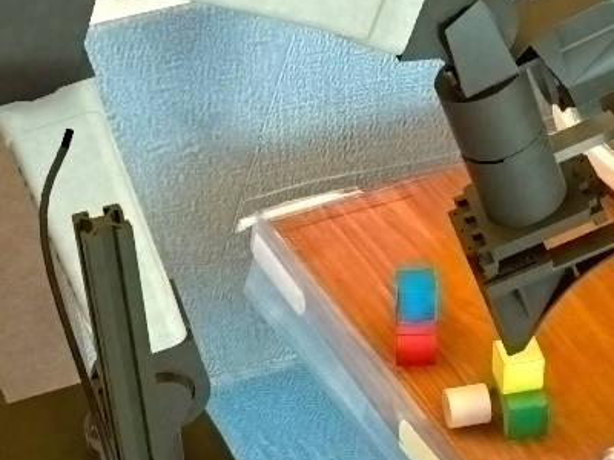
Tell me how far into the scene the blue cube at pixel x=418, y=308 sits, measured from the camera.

roughly 117.0 centimeters

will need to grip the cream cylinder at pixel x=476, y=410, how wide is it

roughly 3.5 centimeters

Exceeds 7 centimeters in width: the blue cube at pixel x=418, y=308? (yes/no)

no

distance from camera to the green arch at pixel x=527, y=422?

roughly 112.0 centimeters

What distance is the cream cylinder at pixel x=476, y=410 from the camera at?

roughly 112.2 centimeters

